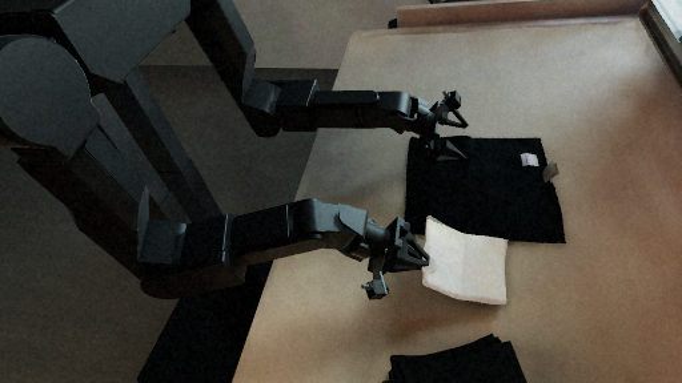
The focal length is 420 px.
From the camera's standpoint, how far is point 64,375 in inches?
62.93

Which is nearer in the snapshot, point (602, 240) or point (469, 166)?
point (602, 240)

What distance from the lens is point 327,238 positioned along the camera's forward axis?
0.70m

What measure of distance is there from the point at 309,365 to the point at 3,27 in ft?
2.12

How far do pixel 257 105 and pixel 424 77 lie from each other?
56.4 cm

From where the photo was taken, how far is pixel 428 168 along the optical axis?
1.01m

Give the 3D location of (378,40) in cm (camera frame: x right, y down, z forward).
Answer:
(13.2, -52.4, 146.4)

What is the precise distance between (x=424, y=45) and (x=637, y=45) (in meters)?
0.61

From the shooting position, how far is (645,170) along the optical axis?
907 mm

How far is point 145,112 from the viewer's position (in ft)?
2.58

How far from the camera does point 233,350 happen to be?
1.31 metres

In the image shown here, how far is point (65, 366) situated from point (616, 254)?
1.86 metres

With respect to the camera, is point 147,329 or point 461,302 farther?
point 147,329

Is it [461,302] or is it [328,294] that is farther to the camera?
[328,294]

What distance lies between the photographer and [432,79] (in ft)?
4.13

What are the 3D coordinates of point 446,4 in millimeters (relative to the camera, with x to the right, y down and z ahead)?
(359, -634, 1432)

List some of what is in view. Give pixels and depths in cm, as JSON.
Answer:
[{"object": "folded white towel", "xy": [466, 261], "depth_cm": 79.2}]

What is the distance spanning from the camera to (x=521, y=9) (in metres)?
1.39
